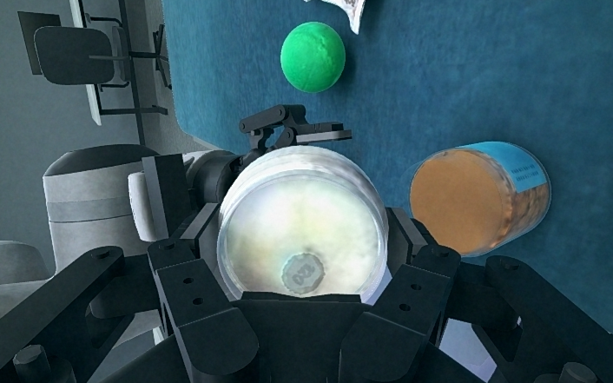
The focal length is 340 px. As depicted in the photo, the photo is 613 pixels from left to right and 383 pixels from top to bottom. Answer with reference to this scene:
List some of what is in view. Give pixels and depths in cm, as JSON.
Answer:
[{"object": "green ball", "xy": [313, 66], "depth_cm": 30.3}]

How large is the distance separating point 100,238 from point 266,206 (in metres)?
0.26

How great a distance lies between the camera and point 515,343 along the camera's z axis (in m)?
0.10

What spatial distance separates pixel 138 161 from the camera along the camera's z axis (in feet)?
1.14

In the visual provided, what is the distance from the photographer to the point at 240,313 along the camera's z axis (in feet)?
0.22

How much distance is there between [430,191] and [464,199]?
0.02 meters

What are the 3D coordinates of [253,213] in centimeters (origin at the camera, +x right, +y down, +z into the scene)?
(-2.1, 0.8, 13.0)

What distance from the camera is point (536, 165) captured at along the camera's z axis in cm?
20.6

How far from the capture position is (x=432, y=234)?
0.22 m

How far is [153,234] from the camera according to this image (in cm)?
30.2

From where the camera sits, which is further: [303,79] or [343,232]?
[303,79]

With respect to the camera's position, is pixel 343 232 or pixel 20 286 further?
pixel 20 286

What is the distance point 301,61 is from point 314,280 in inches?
8.79

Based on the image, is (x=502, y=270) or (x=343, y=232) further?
(x=343, y=232)

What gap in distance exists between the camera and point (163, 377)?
0.06 meters

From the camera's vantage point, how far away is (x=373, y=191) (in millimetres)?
135

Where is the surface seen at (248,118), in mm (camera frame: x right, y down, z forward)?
(-49, -62, 287)

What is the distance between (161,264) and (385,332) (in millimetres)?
66
